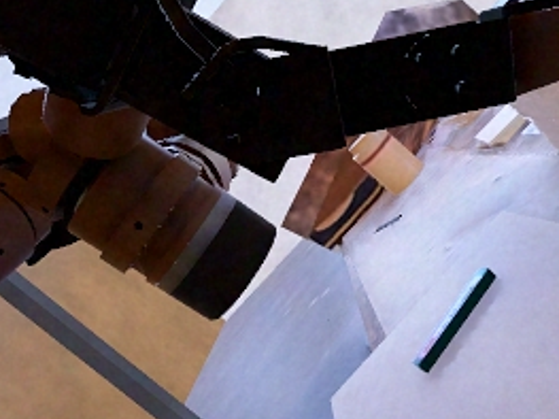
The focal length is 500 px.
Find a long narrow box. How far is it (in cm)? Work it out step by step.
Position in the image: (443, 337)
Endpoints: (418, 367), (489, 270)
Size in the image = √((489 − 418)² + (367 − 270)²) = 120 px
True size ≈ 11.6 cm
Distance from the camera = focal length × true size ÷ size in the image = 500 × 11.6 ÷ 120 = 48.3 cm
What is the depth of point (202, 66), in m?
0.110
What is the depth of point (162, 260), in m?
0.300
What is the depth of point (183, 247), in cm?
29.9
